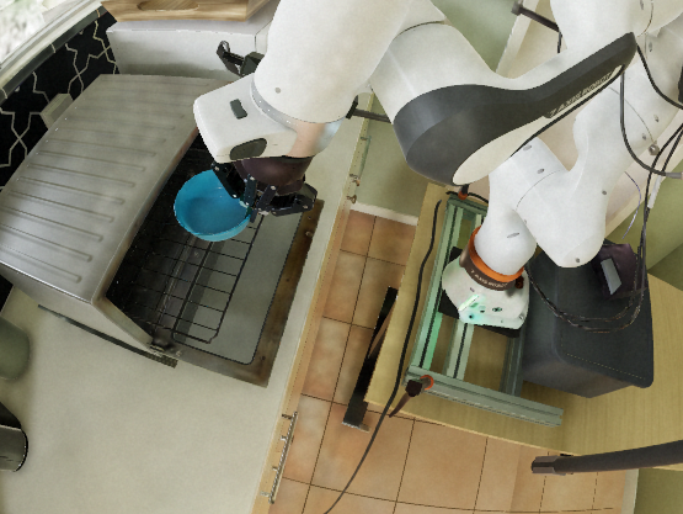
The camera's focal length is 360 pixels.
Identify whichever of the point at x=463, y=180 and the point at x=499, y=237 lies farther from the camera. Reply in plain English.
In this photo, of the point at x=463, y=180 and the point at x=499, y=237, the more distant one is the point at x=499, y=237.
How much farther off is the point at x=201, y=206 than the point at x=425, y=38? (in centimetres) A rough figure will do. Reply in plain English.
The point at x=201, y=206 is farther from the camera than the point at x=425, y=38 by 26 cm.
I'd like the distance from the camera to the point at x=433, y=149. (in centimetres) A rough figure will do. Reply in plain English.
The distance between the camera and the point at x=433, y=149 comes out to 24 cm.
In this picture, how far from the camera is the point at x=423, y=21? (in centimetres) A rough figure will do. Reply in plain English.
Looking through the camera, the point at x=423, y=21 is about 24 cm away.
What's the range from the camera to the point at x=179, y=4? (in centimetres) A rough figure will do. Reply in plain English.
The camera is separated from the point at x=179, y=4 by 60 cm.
